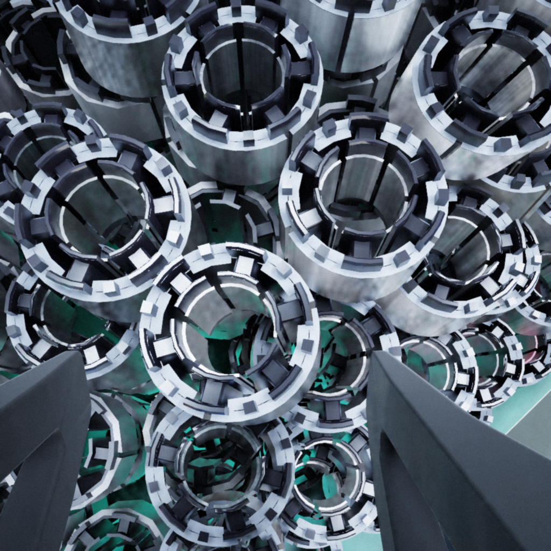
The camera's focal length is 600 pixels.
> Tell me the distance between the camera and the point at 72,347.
Estimated at 152 millimeters.
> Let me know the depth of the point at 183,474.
Looks like 150 millimeters.
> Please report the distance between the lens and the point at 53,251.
The depth is 138 millimeters.
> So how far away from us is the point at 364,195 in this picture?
Maybe 154 millimeters.
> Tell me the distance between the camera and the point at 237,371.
Looks like 248 millimeters.
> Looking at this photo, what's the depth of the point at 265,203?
It's roughly 167 millimeters from the lens.
